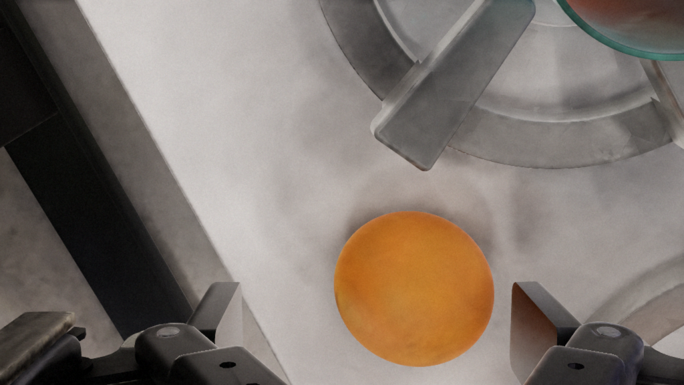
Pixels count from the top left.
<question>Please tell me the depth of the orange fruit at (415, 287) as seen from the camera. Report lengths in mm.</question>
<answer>Maybe 179 millimeters.</answer>
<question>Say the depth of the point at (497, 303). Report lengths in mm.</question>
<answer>It's roughly 225 millimeters from the lens.</answer>
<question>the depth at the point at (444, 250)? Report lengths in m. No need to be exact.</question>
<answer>The depth is 0.18 meters.</answer>
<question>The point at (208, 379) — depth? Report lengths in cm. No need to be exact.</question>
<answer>About 11 centimeters from the camera.</answer>
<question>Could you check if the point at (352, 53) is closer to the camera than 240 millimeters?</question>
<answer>Yes</answer>
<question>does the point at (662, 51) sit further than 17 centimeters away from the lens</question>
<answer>No</answer>
